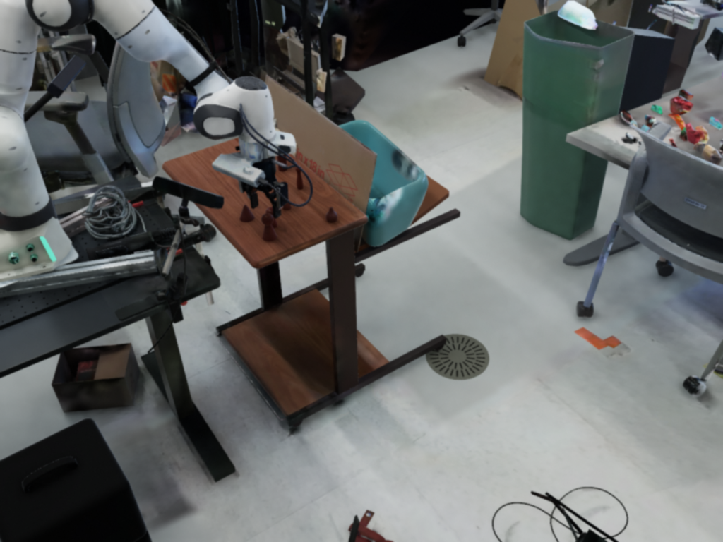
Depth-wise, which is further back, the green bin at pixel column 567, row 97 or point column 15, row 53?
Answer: green bin at pixel column 567, row 97
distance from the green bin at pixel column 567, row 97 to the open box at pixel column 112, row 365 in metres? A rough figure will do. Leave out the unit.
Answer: 1.9
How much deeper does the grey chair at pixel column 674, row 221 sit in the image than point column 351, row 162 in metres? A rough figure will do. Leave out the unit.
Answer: 0.4
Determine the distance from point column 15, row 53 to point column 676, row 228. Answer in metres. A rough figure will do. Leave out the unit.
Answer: 2.0
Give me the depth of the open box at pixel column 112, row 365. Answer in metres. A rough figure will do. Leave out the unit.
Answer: 2.4
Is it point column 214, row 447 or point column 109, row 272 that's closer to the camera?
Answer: point column 109, row 272
